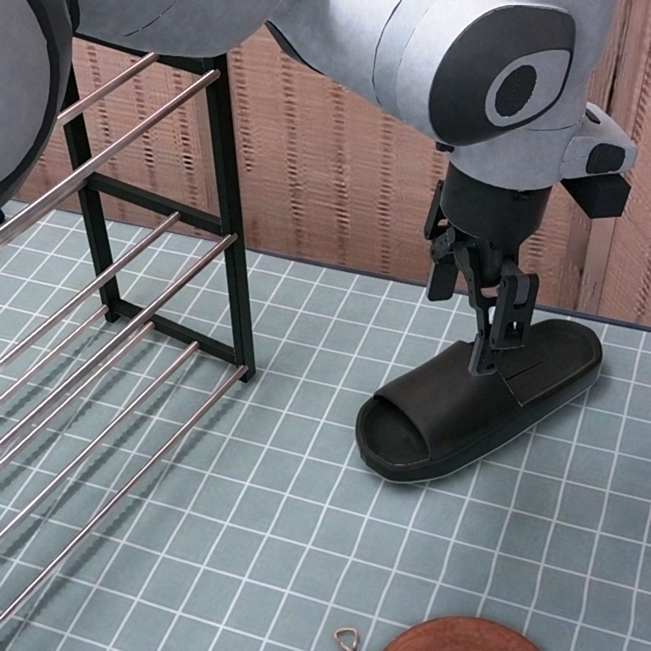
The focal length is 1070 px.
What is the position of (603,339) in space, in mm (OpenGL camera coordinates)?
(285, -14, -1098)

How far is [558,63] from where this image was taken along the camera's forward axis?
625 mm

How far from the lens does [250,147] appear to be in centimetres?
125.3

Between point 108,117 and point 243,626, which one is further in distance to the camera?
point 108,117

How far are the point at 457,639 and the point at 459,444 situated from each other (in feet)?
0.590

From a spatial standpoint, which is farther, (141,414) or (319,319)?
(319,319)

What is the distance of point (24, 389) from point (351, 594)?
40.5cm

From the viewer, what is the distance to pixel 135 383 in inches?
42.20

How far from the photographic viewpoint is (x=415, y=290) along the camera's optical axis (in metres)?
1.164

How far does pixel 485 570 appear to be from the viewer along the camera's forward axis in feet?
2.941

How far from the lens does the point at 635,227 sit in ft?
4.034

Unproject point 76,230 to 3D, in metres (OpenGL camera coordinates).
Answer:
(-0.293, 0.112, -1.263)

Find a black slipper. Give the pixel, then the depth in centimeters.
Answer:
[413, 447], 97.5 centimeters

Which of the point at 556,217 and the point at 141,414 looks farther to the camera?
the point at 556,217

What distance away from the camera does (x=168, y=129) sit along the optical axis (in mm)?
1264

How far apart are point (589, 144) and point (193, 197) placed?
69.2 cm

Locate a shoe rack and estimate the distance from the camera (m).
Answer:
(143, 198), 0.987 m

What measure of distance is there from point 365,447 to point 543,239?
0.454m

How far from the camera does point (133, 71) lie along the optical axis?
84.5cm
